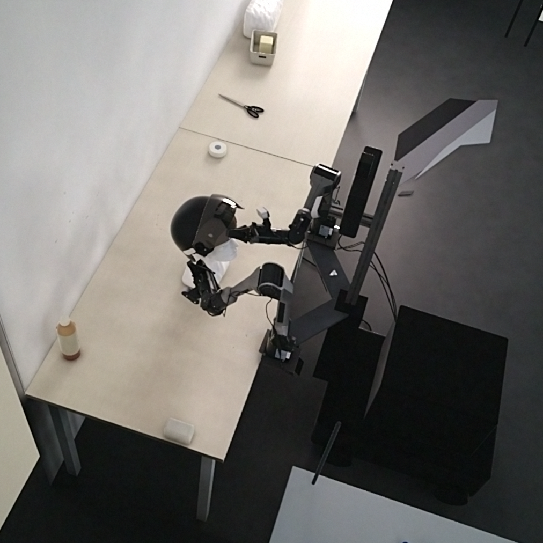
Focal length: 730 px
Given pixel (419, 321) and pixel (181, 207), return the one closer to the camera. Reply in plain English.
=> Pixel (181, 207) is nearer.
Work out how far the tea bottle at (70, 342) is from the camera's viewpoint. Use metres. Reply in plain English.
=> About 2.36 meters.
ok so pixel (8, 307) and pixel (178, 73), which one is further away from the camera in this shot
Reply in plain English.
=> That would be pixel (178, 73).
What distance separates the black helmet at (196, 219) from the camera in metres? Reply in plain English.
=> I'd estimate 2.40 meters.
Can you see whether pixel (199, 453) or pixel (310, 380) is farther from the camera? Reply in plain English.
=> Looks like pixel (310, 380).
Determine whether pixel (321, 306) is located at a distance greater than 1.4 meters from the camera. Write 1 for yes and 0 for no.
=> 1
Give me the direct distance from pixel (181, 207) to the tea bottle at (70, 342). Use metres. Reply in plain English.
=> Straight line: 0.58 meters.
